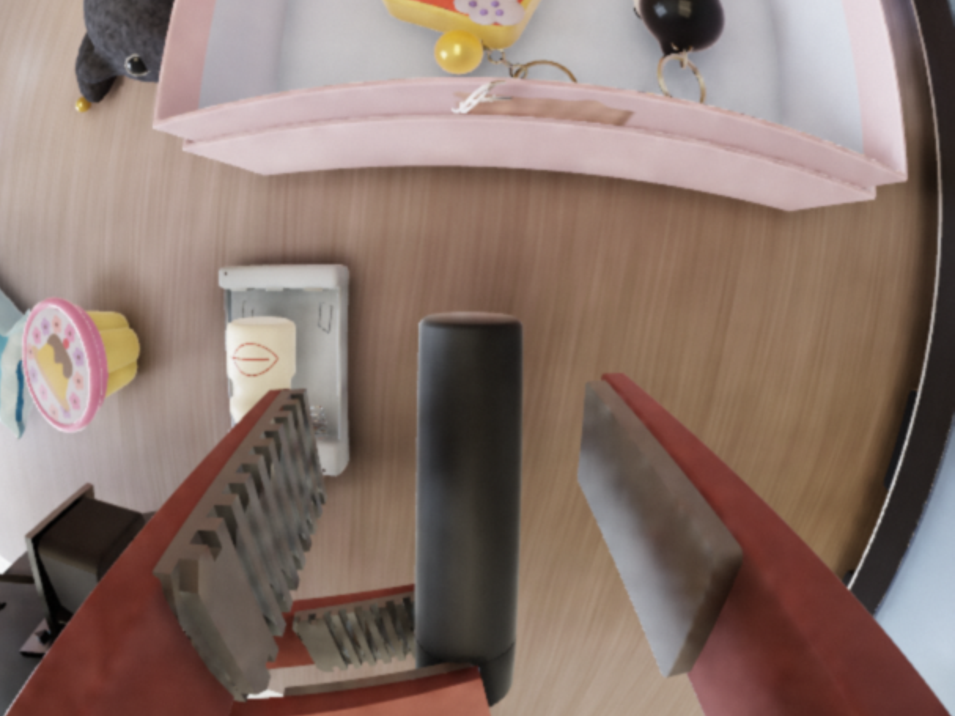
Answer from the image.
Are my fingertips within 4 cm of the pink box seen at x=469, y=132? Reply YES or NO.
NO
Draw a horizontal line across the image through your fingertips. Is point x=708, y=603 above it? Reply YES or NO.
NO
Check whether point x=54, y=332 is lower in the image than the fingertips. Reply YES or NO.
NO
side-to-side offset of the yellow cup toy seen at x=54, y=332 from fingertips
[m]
left by 0.157 m
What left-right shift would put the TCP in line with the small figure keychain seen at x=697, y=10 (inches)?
right by 3.0 in
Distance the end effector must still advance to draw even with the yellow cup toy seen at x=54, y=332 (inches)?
approx. 3.0 in
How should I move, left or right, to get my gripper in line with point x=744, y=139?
right
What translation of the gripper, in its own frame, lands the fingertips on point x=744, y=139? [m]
right by 0.070 m, up by 0.058 m, forward by 0.033 m
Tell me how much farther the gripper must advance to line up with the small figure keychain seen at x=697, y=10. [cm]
approx. 6.4 cm
